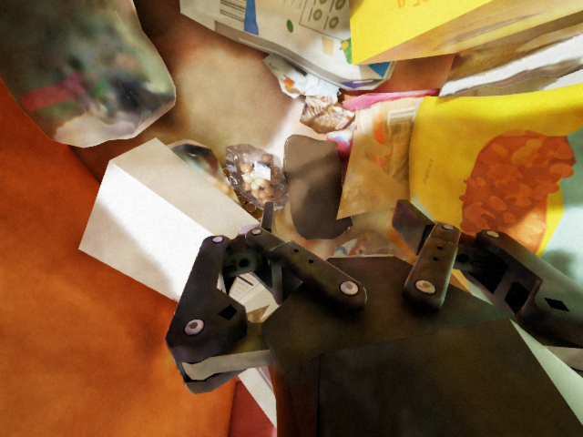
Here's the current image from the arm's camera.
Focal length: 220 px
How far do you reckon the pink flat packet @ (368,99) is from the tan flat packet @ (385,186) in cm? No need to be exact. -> about 9 centimetres
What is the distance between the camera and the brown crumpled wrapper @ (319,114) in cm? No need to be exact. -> about 19 centimetres
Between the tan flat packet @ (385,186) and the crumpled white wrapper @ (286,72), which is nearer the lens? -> the crumpled white wrapper
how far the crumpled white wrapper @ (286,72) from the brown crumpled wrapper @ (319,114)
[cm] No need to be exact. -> about 4 centimetres
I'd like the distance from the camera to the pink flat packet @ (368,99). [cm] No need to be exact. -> about 21 centimetres
